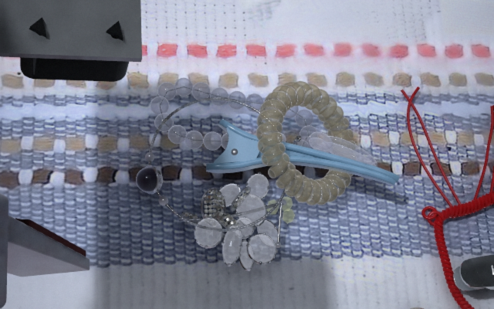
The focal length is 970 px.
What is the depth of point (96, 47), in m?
0.206
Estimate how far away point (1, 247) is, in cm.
21.3
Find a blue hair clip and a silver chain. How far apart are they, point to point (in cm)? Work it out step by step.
Blue hair clip: pixel (358, 161), depth ≈ 38.9 cm
Silver chain: pixel (147, 183), depth ≈ 38.0 cm
Difference in the image plane ≈ 8.5 cm
Depth difference = 38.9 - 38.0 = 0.9 cm
Straight-line distance = sqrt(difference in the image plane^2 + depth difference^2) = sqrt(8.5^2 + 0.9^2) = 8.5 cm
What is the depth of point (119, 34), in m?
0.206
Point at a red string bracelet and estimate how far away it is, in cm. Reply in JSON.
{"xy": [444, 258], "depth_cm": 40.1}
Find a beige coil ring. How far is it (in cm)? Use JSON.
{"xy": [269, 109], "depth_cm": 39.4}
